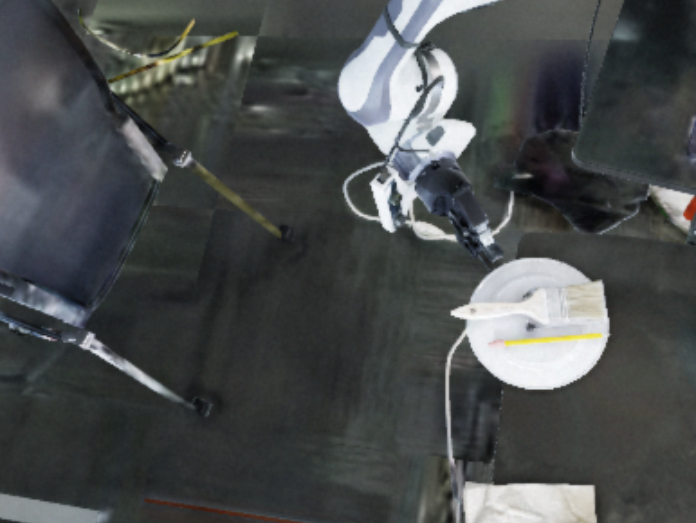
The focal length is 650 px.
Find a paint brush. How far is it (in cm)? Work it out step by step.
Position in the image: (549, 307)
Opposite edges: (463, 318), (605, 301)
Apparent span = √((605 − 463)² + (318 − 301)²) = 143 px
Real span ≈ 19.1 cm
Distance from the camera = focal length × real span ÷ apparent span = 650 × 19.1 ÷ 143 = 86.8 cm
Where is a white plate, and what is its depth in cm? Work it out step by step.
Position in the image: (520, 368)
Opposite edges: (470, 344), (596, 360)
Apparent span = √((596 − 470)² + (360 − 344)²) = 127 px
Real span ≈ 16.8 cm
Distance from the camera = focal length × real span ÷ apparent span = 650 × 16.8 ÷ 127 = 86.0 cm
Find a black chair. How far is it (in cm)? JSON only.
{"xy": [54, 222], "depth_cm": 118.1}
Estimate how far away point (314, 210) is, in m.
1.82
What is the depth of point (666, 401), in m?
0.84
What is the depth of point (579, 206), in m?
1.59
